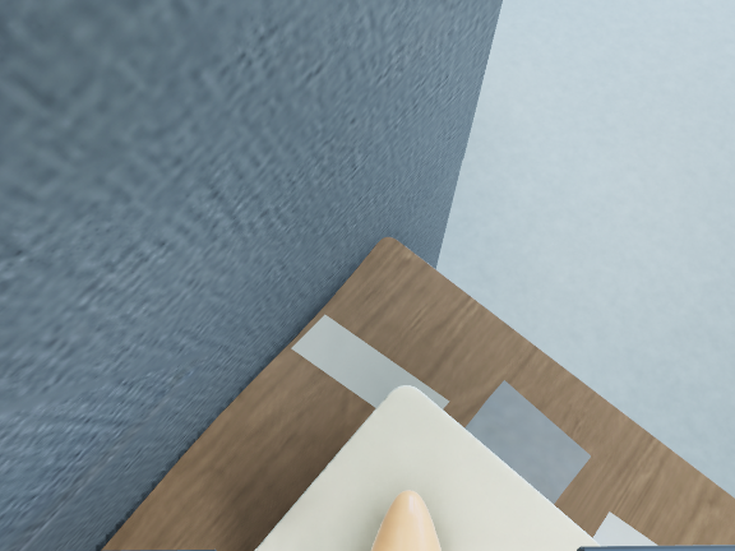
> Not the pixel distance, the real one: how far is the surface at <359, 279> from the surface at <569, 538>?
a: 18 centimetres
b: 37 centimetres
a
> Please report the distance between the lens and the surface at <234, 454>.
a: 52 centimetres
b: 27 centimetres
b
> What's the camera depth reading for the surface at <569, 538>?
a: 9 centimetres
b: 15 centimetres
b
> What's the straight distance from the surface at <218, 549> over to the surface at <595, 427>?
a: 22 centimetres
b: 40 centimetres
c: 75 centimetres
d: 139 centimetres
a
